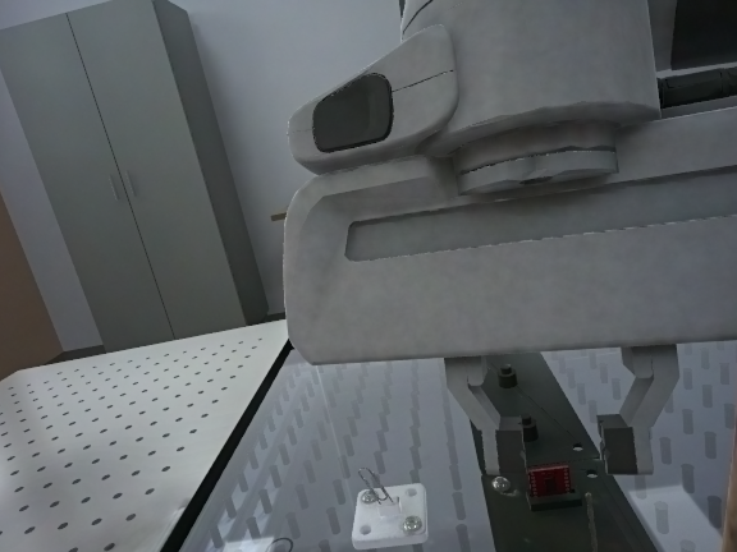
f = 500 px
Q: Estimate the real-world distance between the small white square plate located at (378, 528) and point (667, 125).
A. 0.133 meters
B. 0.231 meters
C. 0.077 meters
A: B
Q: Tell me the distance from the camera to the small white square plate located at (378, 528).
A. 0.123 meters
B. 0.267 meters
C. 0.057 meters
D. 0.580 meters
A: B
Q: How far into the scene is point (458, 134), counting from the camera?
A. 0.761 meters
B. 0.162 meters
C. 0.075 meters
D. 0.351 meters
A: B
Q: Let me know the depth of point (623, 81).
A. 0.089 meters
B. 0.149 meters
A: B
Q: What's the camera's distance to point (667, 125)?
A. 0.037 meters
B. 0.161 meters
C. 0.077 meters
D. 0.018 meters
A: B
